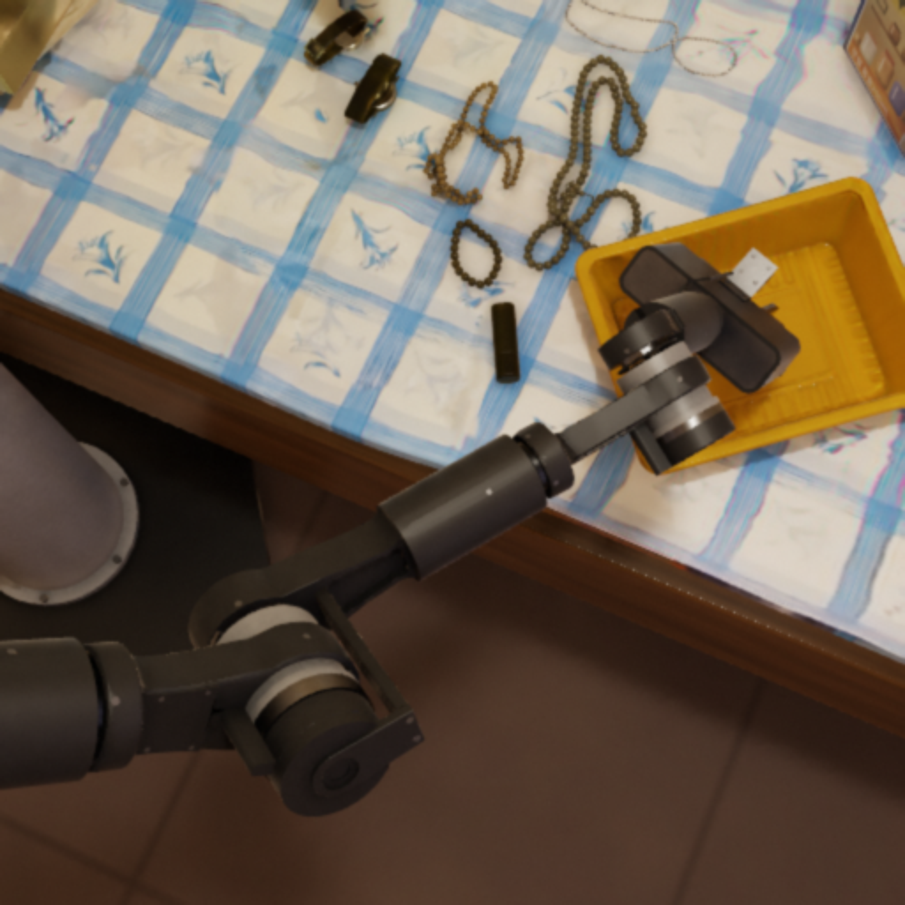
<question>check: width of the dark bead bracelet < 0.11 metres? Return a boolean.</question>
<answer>true</answer>
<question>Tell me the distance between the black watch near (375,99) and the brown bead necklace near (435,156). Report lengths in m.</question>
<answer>0.10 metres</answer>
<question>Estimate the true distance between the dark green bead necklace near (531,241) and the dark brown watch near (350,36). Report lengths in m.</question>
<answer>0.29 metres</answer>
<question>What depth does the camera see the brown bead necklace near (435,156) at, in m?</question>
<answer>1.35 metres</answer>
